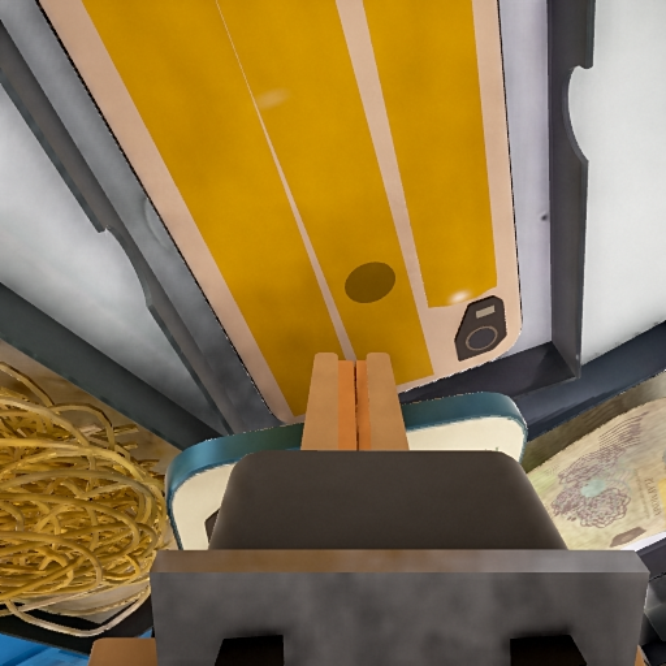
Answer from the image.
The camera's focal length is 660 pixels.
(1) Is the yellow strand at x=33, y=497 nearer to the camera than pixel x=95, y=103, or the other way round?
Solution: The nearer one is pixel x=95, y=103.
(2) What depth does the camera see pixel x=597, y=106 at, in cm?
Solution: Maybe 15.3 cm.
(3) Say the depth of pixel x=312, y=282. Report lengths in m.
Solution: 0.156 m.
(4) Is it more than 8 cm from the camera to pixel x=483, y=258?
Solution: yes
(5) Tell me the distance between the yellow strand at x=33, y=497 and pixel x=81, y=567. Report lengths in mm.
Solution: Straight line: 48 mm.
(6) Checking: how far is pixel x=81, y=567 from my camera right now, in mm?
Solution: Roughly 203 mm from the viewpoint.
